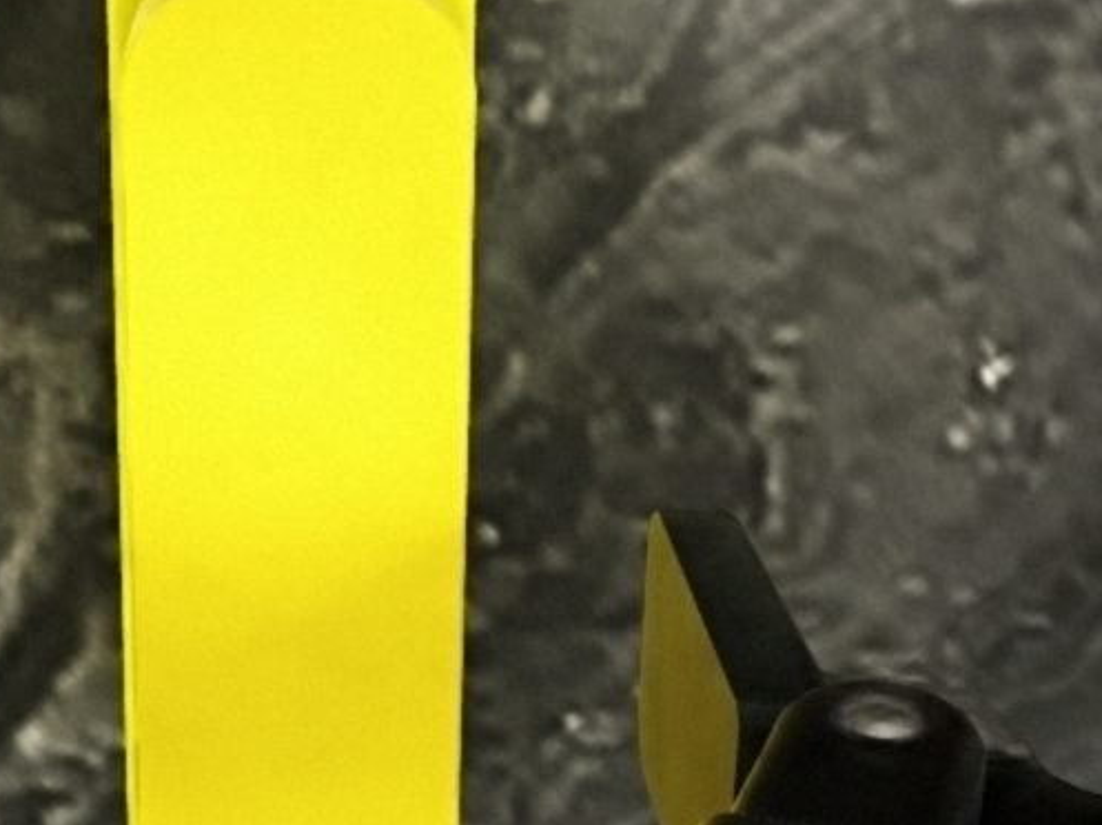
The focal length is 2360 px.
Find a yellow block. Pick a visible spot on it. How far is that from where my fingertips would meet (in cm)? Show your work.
Where the fingertips would meet: at (294, 600), depth ≈ 19.0 cm
Yellow block: at (320, 619), depth ≈ 19.9 cm
Forward = object depth - fingertip depth = 19.9 - 19.0 = 0.9 cm
Right of the fingertips ≈ 0.2 cm
Down from the fingertips ≈ 0.2 cm
Distance = √(forward² + right² + down²) = √(0.9² + 0.2² + 0.2²) = 0.9 cm
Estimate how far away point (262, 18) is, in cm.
18.3
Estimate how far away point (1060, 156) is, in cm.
24.6
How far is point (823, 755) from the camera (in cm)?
13.7
